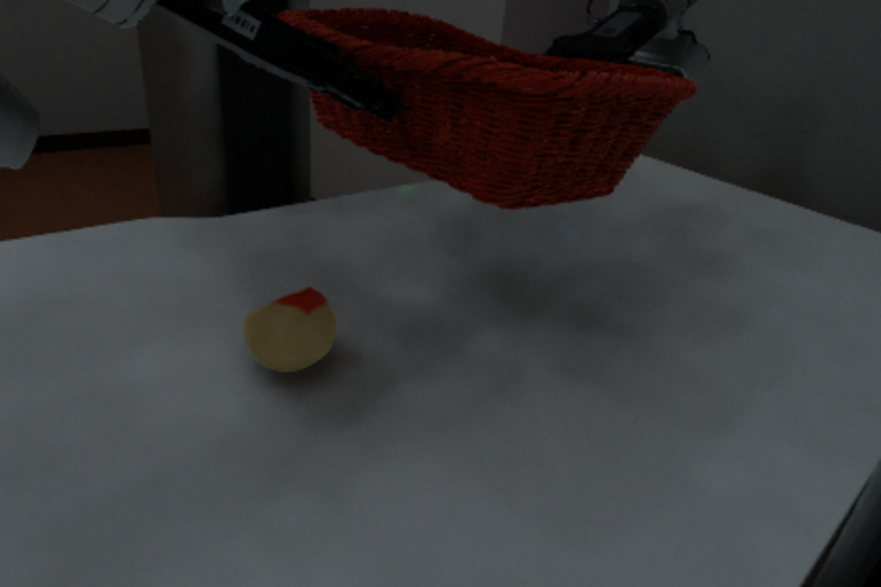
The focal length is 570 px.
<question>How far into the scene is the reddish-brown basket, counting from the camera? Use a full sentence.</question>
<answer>Relative to the camera, the reddish-brown basket sits at a depth of 31.2 centimeters.</answer>
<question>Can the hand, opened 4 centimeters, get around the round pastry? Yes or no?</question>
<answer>no</answer>
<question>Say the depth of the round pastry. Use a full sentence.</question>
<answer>Along the camera's viewing axis, the round pastry is 35.5 centimeters out.</answer>
